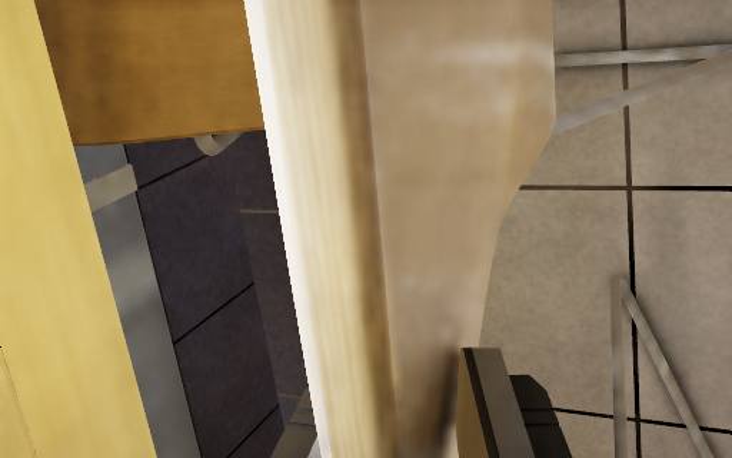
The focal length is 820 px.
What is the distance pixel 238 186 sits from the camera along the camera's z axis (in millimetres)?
1147

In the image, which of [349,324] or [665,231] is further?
[665,231]

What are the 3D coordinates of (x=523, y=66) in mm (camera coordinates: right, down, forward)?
(62, -64, 325)

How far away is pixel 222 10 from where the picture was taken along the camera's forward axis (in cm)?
52.7

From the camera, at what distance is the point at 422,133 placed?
0.09 meters

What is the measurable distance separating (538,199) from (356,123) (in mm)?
916

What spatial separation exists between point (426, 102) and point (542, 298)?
94.1cm

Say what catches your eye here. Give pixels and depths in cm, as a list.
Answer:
- wooden chair [621, 427]: 76.6 cm

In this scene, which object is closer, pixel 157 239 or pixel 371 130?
pixel 371 130

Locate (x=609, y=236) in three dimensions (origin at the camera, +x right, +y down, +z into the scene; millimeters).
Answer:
(278, 9, 937)

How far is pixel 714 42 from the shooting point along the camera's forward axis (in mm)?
816

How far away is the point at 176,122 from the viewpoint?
0.57 metres

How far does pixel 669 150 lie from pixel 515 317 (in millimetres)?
283

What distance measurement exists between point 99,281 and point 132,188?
2.062ft

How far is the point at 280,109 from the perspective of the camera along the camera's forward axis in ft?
0.22

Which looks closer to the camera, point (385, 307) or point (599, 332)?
point (385, 307)

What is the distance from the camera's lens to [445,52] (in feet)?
0.33

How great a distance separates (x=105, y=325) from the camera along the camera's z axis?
367mm
